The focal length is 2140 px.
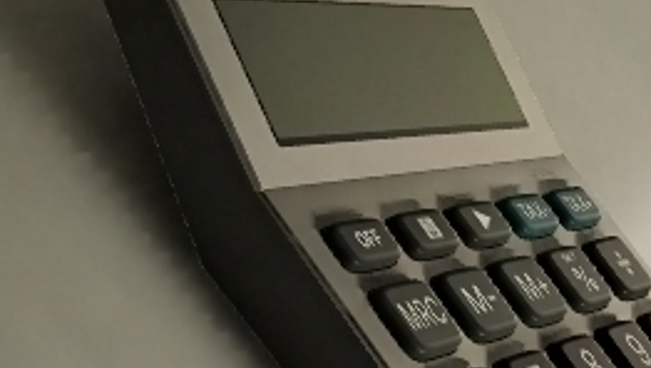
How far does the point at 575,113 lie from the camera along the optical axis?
16.59 inches

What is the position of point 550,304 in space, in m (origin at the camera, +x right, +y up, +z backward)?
(0.032, -0.017, -0.300)

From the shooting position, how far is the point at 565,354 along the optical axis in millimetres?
292

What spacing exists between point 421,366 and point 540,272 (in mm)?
47

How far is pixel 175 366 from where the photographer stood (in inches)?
9.90

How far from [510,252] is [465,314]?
31 millimetres

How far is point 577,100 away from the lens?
428 millimetres

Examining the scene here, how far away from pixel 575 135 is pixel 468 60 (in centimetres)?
8.1

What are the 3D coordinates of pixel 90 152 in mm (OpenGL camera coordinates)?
(-30, 4, -275)

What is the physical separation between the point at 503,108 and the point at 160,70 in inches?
3.32

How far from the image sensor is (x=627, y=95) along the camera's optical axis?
454 millimetres

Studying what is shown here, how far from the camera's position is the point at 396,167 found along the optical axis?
0.976 ft

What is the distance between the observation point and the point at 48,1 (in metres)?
0.297

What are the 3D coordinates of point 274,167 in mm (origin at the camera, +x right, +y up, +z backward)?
(-6, 2, -269)

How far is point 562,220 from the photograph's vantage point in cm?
32.9

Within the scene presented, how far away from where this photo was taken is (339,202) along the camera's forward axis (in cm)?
27.7
